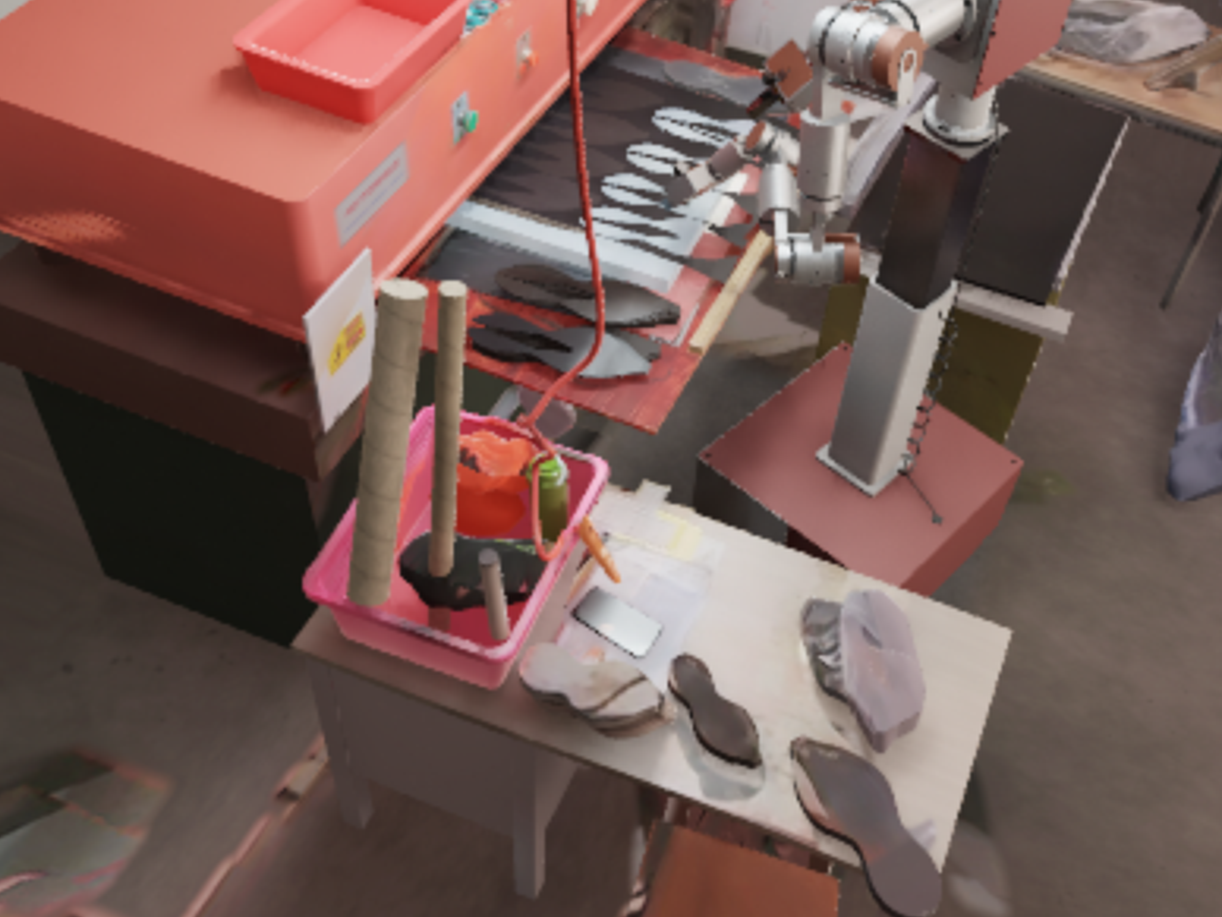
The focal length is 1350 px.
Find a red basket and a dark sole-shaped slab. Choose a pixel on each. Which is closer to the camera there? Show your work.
Red basket: pixel (388, 17), depth ≈ 249.6 cm
Dark sole-shaped slab: pixel (839, 776), depth ≈ 226.2 cm
Depths: 226.2 < 249.6
Closer to the camera: dark sole-shaped slab
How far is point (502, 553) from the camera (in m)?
2.301
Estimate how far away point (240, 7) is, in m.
2.456
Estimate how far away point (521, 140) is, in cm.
288.7
